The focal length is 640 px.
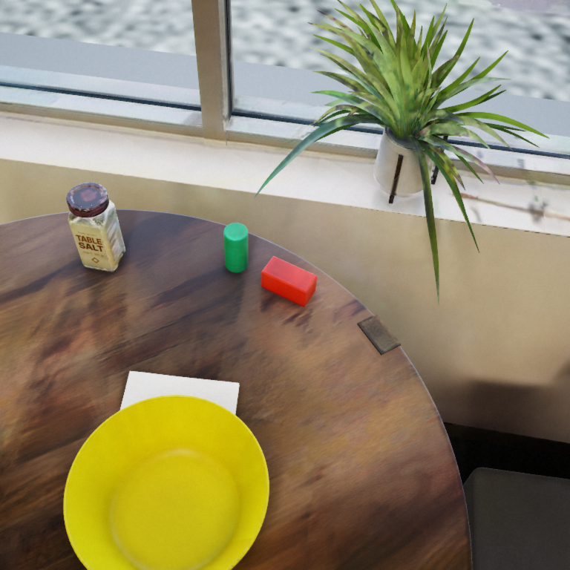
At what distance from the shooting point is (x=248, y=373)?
0.692 meters

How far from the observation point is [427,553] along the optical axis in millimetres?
585

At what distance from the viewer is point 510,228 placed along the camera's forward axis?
111.3cm

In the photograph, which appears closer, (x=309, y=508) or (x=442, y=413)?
(x=309, y=508)

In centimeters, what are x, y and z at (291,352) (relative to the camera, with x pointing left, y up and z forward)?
(-0.7, -7.6, 71.0)

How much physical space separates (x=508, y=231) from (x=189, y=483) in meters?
0.756

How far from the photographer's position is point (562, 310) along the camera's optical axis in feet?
4.140

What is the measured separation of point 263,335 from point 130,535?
25.1 cm

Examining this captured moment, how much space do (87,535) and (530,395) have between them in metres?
1.248

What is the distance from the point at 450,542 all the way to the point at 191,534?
24.0 cm

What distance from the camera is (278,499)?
0.610 m

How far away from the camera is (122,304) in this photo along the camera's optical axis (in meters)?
0.741

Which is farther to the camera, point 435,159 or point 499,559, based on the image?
point 499,559

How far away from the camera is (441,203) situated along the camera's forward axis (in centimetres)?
114.1

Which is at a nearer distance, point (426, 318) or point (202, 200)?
point (202, 200)

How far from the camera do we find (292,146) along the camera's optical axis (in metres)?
1.200

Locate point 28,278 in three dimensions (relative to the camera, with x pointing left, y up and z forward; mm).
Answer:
(306, 8, 758)

